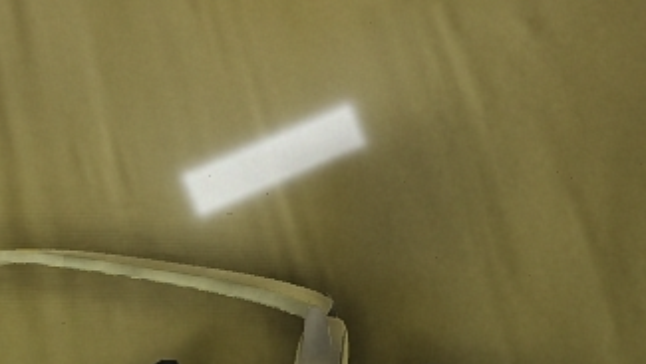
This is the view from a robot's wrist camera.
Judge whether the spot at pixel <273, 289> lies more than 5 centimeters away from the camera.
Yes.
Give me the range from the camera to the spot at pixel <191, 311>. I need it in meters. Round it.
0.14 meters.
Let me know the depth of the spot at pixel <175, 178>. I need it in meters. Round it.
0.13 meters.
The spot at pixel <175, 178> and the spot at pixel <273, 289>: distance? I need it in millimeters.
35 millimeters.
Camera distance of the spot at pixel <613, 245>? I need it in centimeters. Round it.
13 centimeters.
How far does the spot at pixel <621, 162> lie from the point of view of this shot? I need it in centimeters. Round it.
13 centimeters.
